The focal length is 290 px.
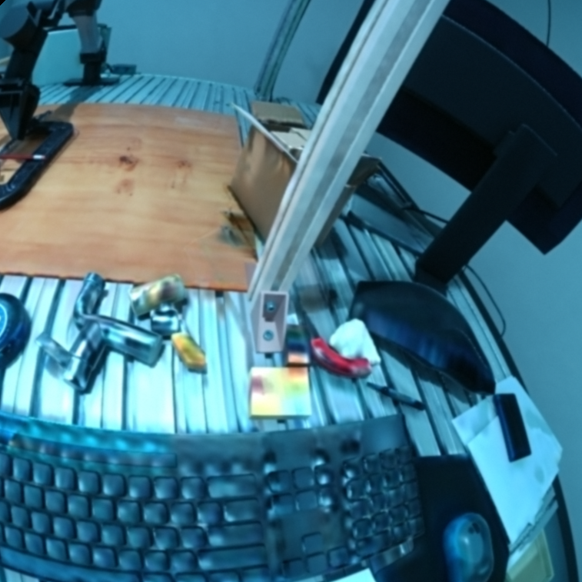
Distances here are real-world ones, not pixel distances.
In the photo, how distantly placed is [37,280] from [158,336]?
172mm

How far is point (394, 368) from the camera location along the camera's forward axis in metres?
0.32

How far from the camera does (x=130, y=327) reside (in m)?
0.22

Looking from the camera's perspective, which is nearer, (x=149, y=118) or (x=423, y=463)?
(x=423, y=463)

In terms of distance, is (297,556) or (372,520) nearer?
(297,556)

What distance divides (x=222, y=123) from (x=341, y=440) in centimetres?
70.0

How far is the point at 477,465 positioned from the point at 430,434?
0.09 meters

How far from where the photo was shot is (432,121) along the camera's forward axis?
376 millimetres

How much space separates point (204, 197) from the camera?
0.40 metres

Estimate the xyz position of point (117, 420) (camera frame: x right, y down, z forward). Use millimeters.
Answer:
(-143, 105, 191)

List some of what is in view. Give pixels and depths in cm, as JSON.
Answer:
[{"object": "screen", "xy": [496, 78], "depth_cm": 27.3}, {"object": "small metallic cylinder", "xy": [170, 321], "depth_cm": 24.2}, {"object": "loose sheet", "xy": [503, 485], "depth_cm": 24.4}, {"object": "black keyboard", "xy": [297, 531], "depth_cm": 16.6}, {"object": "computer mouse", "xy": [473, 562], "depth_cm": 15.2}]

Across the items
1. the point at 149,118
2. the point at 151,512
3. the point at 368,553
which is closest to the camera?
the point at 151,512

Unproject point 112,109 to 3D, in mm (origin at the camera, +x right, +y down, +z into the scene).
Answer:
(-443, -445, 521)

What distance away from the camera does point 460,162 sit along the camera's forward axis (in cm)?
40.1

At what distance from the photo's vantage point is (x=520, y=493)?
0.784ft

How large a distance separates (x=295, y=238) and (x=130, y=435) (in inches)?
7.96

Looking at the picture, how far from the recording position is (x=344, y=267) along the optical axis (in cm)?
42.9

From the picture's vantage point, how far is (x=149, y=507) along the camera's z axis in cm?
14.1
